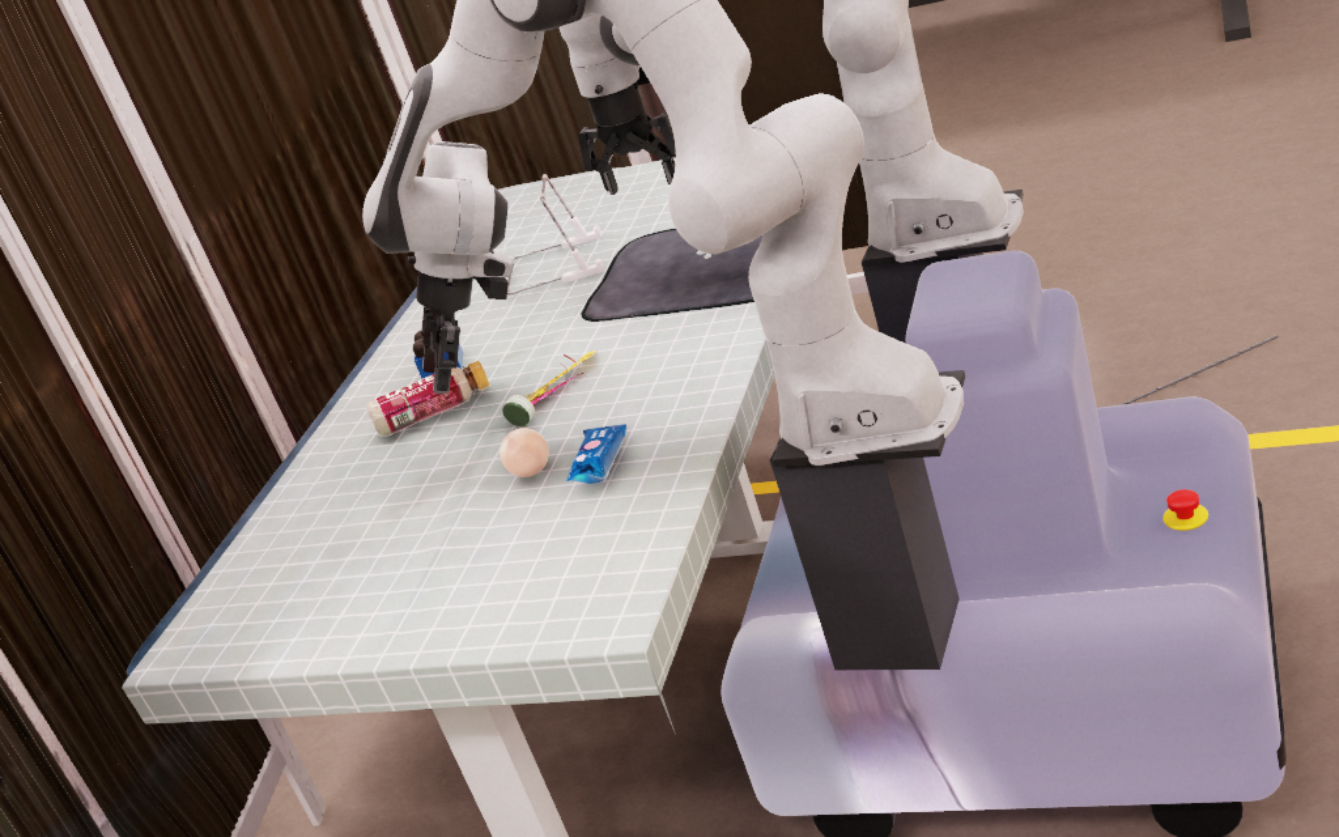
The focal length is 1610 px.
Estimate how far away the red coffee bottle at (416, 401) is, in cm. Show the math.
Actual span ≈ 15.5 cm
Edge pixels: (372, 421), (474, 377)
Span in pixels = √((474 - 372)² + (421 - 377)²) = 111 px
Distance from the camera = focal length × actual span / span in pixels = 1610 × 15.5 / 111 = 224.8 cm
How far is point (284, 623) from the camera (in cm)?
193.9
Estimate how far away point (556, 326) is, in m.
2.431
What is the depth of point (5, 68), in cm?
240.2
